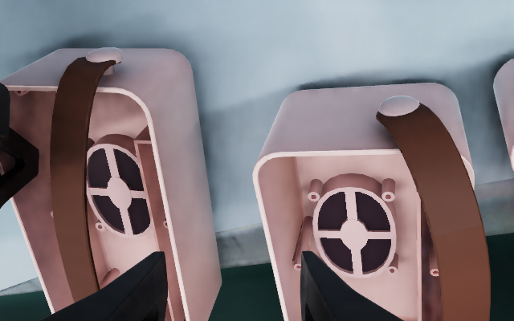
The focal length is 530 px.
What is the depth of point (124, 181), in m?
0.30
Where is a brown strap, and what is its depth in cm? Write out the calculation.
Pixel: (79, 281)
Edge pixels: (68, 284), (89, 61)
Apparent size = sqrt((89 - 68)**2 + (284 - 61)**2) = 224 px
Real size ~ 10.2 cm
Distance = focal length * real size / apparent size = 530 * 10.2 / 224 = 24.1 cm
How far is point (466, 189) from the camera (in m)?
0.19
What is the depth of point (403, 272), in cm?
31.0
